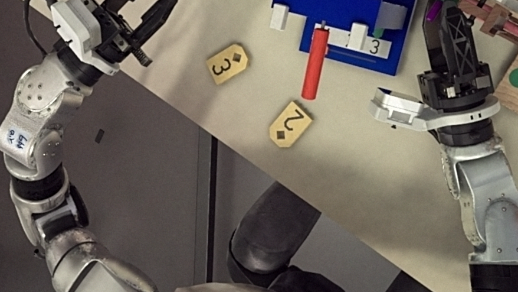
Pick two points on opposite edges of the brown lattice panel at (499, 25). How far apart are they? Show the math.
Physical size ≈ 2.4 cm
Edges: (493, 37), (507, 10)
Size in pixels = √((507 − 493)² + (37 − 10)²) = 30 px
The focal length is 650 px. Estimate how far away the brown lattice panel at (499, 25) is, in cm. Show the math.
Depth = focal length × physical size / size in pixels = 650 × 2.4 / 30 = 52.0 cm
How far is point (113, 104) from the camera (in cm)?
190.4
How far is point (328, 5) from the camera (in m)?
0.651
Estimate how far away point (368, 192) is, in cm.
79.6
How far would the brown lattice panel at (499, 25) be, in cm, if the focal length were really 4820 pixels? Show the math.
Depth = focal length × physical size / size in pixels = 4820 × 2.4 / 30 = 385.6 cm
